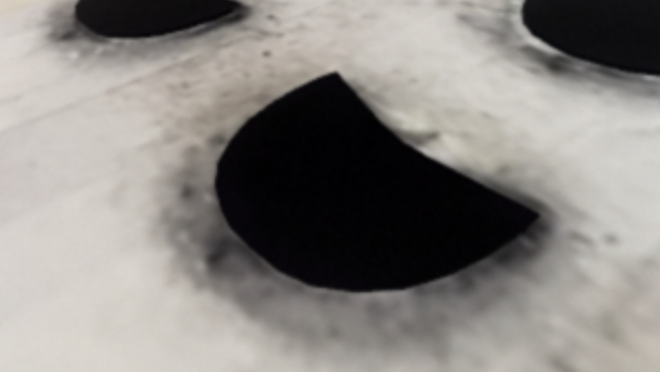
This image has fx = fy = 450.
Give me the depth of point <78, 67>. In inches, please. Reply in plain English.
The distance between the lens and point <78, 67> is 4.4 inches.
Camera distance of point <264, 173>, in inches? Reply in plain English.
Measured from the camera, point <264, 173> is 3.1 inches away.
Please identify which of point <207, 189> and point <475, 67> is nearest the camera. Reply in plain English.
From the camera's viewpoint, the closer of point <207, 189> and point <475, 67> is point <207, 189>.
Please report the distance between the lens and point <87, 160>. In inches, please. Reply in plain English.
The distance between the lens and point <87, 160> is 3.4 inches.
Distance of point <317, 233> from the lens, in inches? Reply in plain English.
Relative to the camera, point <317, 233> sits at a depth of 2.8 inches.
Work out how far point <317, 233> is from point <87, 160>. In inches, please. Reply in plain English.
In the real scene, point <317, 233> and point <87, 160> are separated by 2.0 inches, point to point.
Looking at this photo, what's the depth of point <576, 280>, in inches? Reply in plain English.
In this image, the depth of point <576, 280> is roughly 2.6 inches.
